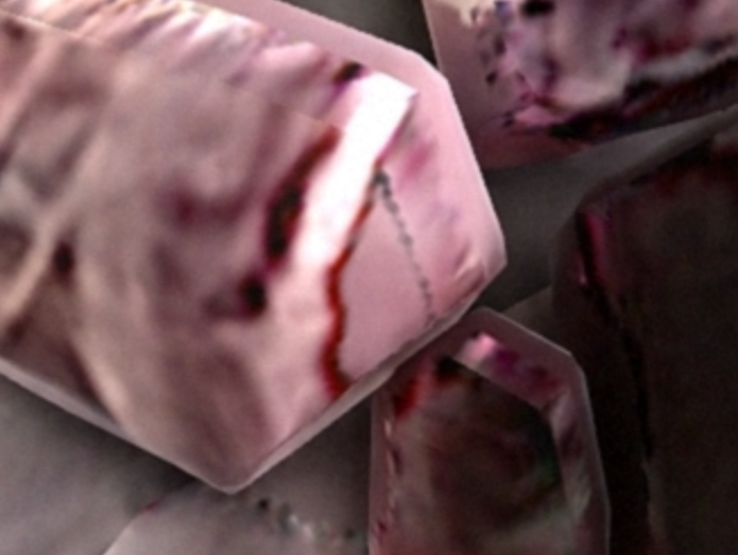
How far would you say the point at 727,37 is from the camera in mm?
247

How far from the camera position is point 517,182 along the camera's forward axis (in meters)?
0.27

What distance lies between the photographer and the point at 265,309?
0.659ft

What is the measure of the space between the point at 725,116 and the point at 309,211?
0.236ft

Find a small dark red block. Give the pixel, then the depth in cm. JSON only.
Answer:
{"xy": [501, 470], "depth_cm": 20.5}

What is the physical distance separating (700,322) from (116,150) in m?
0.08

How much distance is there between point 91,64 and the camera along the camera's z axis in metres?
0.21

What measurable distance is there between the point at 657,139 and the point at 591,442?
7.7cm

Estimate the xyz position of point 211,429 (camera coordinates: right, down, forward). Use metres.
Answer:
(-0.020, 0.019, 0.211)

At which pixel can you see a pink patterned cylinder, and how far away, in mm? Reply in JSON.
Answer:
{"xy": [329, 234], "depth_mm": 200}

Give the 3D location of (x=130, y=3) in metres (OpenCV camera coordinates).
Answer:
(-0.031, -0.036, 0.213)

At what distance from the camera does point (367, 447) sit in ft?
0.77

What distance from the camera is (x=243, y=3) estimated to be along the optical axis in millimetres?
219

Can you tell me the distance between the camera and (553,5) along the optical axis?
9.31 inches

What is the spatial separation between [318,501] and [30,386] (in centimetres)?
4.2

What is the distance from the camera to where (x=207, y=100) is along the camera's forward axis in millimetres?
203
